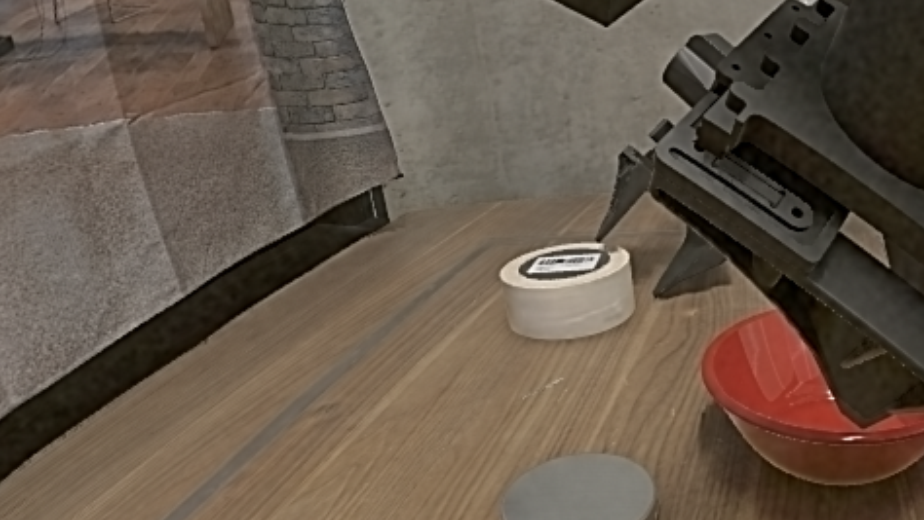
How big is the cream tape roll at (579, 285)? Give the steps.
Real size ~ 11.1 cm
Edges: (504, 302), (631, 281)
Size in pixels = sqrt((631 - 504)**2 + (302 - 281)**2) = 129 px
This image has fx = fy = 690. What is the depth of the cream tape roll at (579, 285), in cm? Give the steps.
Distance = focal length * real size / size in pixels = 690 * 11.1 / 129 = 59.4 cm
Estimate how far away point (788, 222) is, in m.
0.159
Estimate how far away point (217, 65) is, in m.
0.717
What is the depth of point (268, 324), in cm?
76.4
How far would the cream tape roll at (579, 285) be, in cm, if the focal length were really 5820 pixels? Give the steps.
Distance = focal length * real size / size in pixels = 5820 * 11.1 / 129 = 500.8 cm
